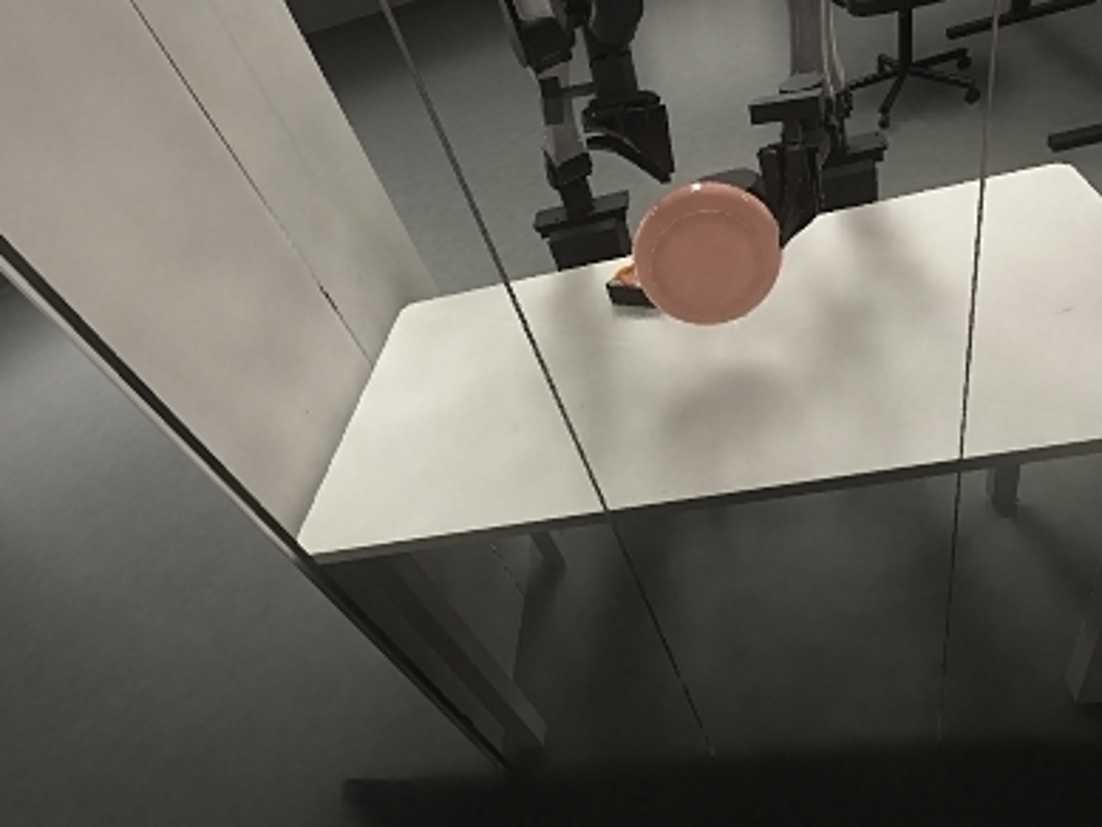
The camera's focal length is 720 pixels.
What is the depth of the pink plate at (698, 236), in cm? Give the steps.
Physical span ≈ 19.0 cm
Edges: (656, 305), (760, 201)
Apparent span = √((760 - 656)² + (305 - 201)²) = 147 px
Depth = focal length · physical span / apparent span = 720 · 19.0 / 147 = 93.1 cm
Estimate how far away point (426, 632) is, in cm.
117.6
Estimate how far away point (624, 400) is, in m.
1.03
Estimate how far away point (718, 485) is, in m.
0.87
